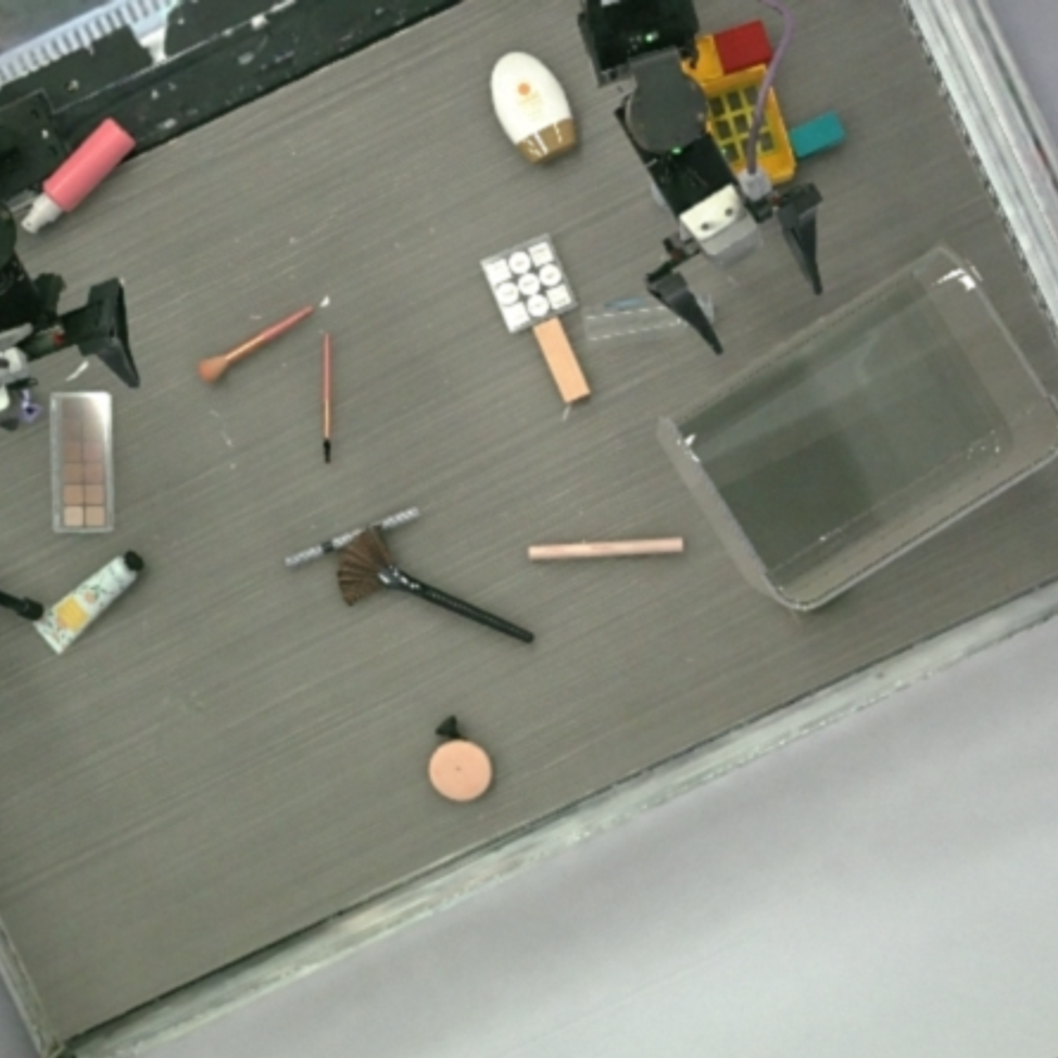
<question>i need the depth for the fan makeup brush at (x=362, y=569)
Answer in m. Roughly is fine. Answer in a sentence.</question>
<answer>The picture puts the fan makeup brush at (x=362, y=569) at a depth of 1.5m.</answer>
<question>Planning a pinch grasp on the clear plastic organizer at (x=907, y=417): how wide is it (m)? Roughly is fine. Answer in a sentence.</question>
<answer>Edge to edge, the clear plastic organizer at (x=907, y=417) spans 0.2m.</answer>
<question>Check whether the eyeshadow palette at (x=70, y=429) measures more than 0.022m from side to side.</question>
<answer>yes</answer>
<question>How long is it, the clear plastic organizer at (x=907, y=417) (m)? Roughly is fine. Answer in a sentence.</question>
<answer>End to end, the clear plastic organizer at (x=907, y=417) spans about 0.3m.</answer>
<question>which is deeper the eyeshadow palette at (x=70, y=429) or the clear plastic organizer at (x=907, y=417)
Answer in a sentence.</question>
<answer>Given the eyeshadow palette at (x=70, y=429) and the clear plastic organizer at (x=907, y=417), the farther one from the lens is the eyeshadow palette.</answer>
